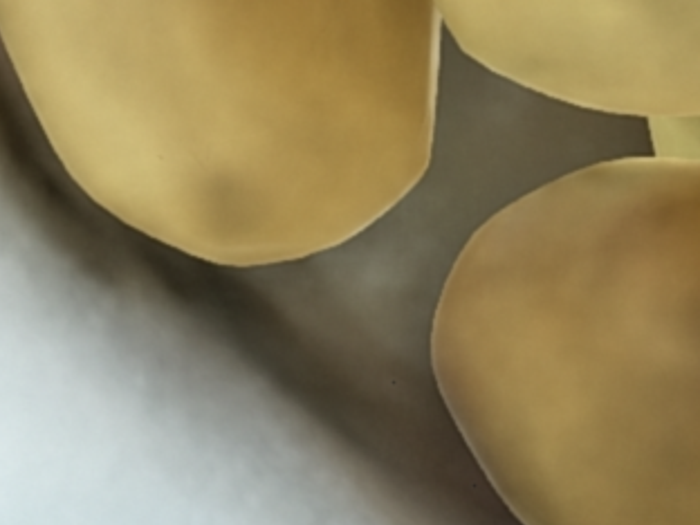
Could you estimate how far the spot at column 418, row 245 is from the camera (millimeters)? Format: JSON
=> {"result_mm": 642}
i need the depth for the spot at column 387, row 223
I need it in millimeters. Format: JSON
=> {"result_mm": 642}
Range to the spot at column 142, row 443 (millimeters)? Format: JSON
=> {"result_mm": 603}
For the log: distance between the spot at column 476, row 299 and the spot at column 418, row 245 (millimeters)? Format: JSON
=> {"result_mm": 34}
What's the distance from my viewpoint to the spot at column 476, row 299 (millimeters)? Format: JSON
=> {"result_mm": 608}
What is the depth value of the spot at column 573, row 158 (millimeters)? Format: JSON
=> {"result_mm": 651}
